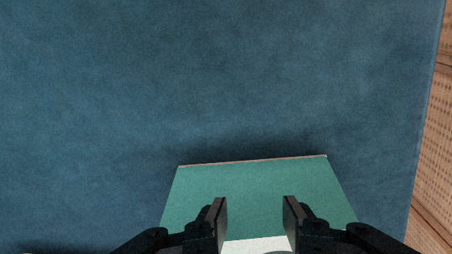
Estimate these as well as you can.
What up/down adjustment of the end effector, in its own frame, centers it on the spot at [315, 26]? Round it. 13 cm up
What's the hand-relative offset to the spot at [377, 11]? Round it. 10 cm to the right, 15 cm up, 7 cm forward
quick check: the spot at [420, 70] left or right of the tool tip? Right
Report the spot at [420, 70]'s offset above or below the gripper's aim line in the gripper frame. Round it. 10 cm up
